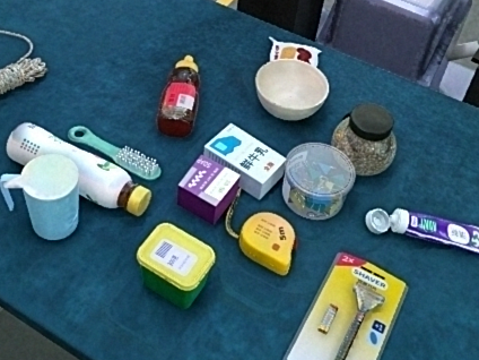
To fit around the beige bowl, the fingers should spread 12cm.
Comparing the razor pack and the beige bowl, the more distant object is the beige bowl.
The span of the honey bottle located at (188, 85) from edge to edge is 6cm.
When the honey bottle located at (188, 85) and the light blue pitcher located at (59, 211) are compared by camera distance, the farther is the honey bottle.
